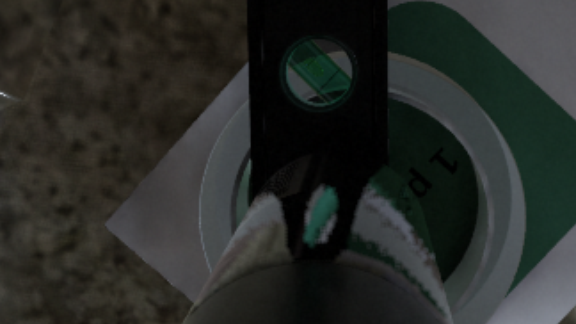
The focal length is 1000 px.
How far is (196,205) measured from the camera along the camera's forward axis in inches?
13.16

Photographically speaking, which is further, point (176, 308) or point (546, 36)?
point (176, 308)

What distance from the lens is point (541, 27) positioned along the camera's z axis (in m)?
0.316

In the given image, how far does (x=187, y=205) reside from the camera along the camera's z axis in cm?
33.5

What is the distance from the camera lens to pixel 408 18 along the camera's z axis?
31.9 centimetres

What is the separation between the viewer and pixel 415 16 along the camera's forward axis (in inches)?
12.54

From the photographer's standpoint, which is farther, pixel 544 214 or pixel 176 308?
pixel 176 308

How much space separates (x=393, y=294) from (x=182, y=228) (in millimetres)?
192

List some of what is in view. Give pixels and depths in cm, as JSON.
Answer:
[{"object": "clear tape roll", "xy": [498, 266], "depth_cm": 29.9}, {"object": "spray can", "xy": [374, 221], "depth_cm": 19.6}]

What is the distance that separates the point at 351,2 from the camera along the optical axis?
0.909 ft

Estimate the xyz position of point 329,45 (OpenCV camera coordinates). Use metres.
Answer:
(0.014, -0.038, 0.322)

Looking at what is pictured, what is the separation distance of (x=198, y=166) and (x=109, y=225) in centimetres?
3.6

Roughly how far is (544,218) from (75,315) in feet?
0.648

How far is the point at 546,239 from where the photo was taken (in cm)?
32.6

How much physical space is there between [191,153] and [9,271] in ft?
0.407

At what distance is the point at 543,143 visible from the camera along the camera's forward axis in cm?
32.1

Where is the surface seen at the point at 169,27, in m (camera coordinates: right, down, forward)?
(-0.046, -0.052, 0.394)
